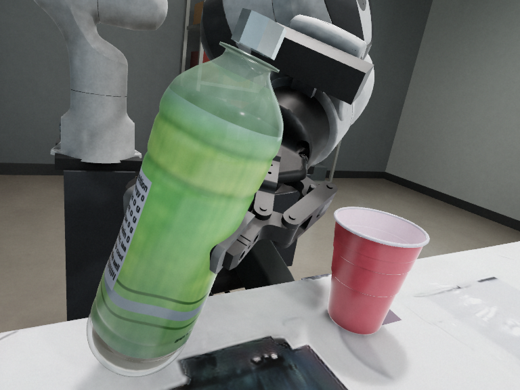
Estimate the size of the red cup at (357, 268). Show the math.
Actual size ≈ 13.0 cm
Opposite edges: (330, 317), (389, 213)
Size in the image = sqrt((389 - 330)^2 + (317 - 213)^2) = 120 px
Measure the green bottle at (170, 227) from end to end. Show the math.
Actual size ≈ 19.1 cm
Opposite edges: (104, 366), (253, 55)
Size in the image = sqrt((253 - 104)^2 + (366 - 55)^2) = 345 px
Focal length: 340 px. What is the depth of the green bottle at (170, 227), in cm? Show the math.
Distance = focal length * actual size / size in the image = 340 * 19.1 / 345 = 18.8 cm
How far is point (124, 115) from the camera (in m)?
0.747
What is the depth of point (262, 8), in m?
0.324
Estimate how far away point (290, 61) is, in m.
0.257
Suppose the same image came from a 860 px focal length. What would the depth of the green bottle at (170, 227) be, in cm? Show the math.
Distance = focal length * actual size / size in the image = 860 * 19.1 / 345 = 47.6 cm
